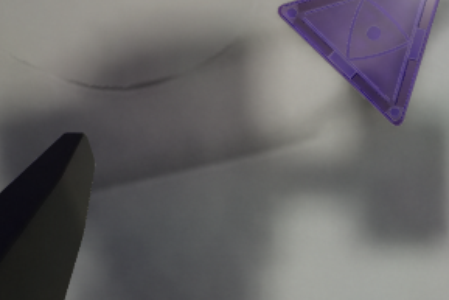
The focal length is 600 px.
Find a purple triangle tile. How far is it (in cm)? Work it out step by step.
Pixel: (395, 5)
Opposite edges: (287, 2), (427, 44)
Apparent size = √((427 − 287)² + (44 − 2)²) = 146 px
Physical size ≈ 6.0 cm
Distance = focal length × physical size / apparent size = 600 × 6.0 / 146 = 24.7 cm
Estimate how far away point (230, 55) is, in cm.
26.1
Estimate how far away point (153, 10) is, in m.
0.259
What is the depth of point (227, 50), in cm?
26.0
